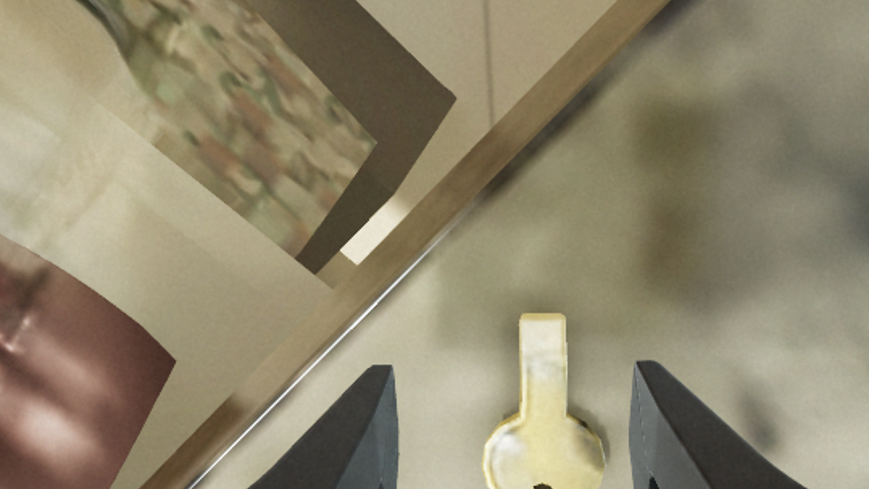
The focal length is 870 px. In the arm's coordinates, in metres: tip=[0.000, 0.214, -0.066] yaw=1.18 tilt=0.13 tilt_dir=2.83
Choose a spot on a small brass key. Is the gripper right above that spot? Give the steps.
Small brass key: pixel (547, 459)
Where the gripper would land: (513, 344)
Error right in the image ~ 0.005 m
Error up in the image ~ -0.017 m
Image right, in the arm's axes = (cos(yaw), sin(yaw)) = (cos(1.18), sin(1.18)) = (0.381, 0.925)
Image up, in the arm's axes = (-sin(yaw), cos(yaw)) = (-0.925, 0.381)
Move = error right * image right + error up * image up = 0.005 * (0.381, 0.925) + (-0.017) * (-0.925, 0.381) = (0.018, -0.002) m
Target = tip + move = (0.000, 0.214) + (0.018, -0.002) = (0.018, 0.212) m
Length of the move = sqrt(0.018**2 + (-0.002)**2) = 0.018 m
Lined up (within 0.02 m)? 0.018 < 0.02, so yes
